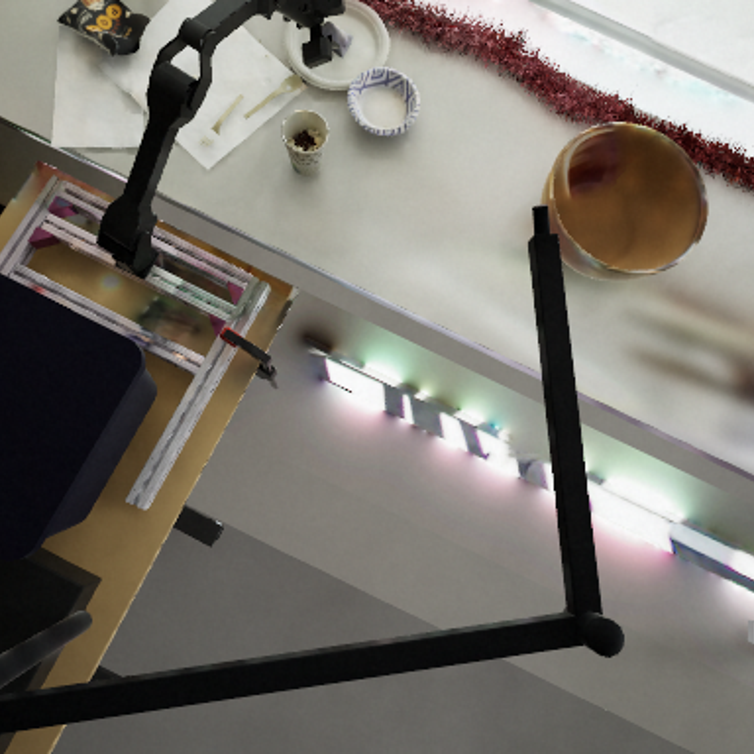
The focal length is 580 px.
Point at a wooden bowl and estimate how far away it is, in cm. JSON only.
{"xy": [603, 220], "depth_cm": 120.1}
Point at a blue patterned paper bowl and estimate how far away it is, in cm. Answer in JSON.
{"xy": [383, 99], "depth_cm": 123.1}
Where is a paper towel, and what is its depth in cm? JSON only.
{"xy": [252, 65], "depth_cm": 122.9}
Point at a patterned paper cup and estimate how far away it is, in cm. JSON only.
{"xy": [291, 122], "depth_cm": 110.8}
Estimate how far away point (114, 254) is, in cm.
107.1
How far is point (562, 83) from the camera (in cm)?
121.2
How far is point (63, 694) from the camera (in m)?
0.56
